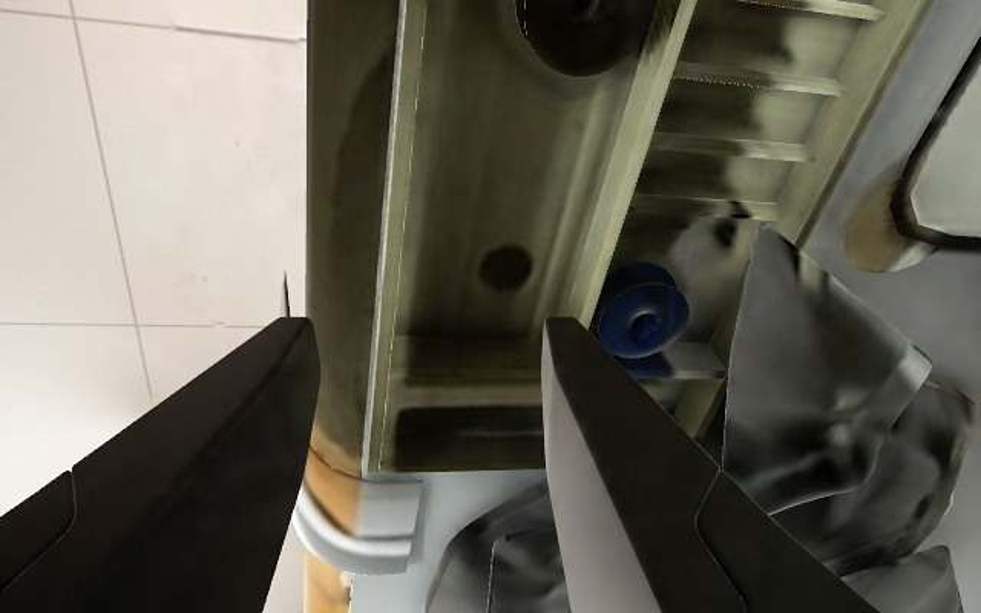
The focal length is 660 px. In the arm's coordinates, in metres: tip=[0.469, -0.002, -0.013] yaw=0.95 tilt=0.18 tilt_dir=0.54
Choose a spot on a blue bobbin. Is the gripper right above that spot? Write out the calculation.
Blue bobbin: at (644, 298)
Where the gripper would land: (408, 186)
Offset right in the picture ≈ 0.049 m
Offset up in the picture ≈ -0.026 m
Picture right, in the arm's axes = (cos(yaw), sin(yaw)) = (cos(0.95), sin(0.95)) = (0.582, 0.813)
Picture up, in the arm's axes = (-sin(yaw), cos(yaw)) = (-0.813, 0.582)
Move = offset right * picture right + offset up * picture up = 0.049 * (0.582, 0.813) + (-0.026) * (-0.813, 0.582) = (0.050, 0.025) m
Goal = tip + move = (0.469, -0.002) + (0.050, 0.025) = (0.519, 0.023) m
Distance to move = sqrt(0.050^2 + 0.025^2) = 0.056 m
Lined up (within 0.02 m)? 0.056 >= 0.02, so no
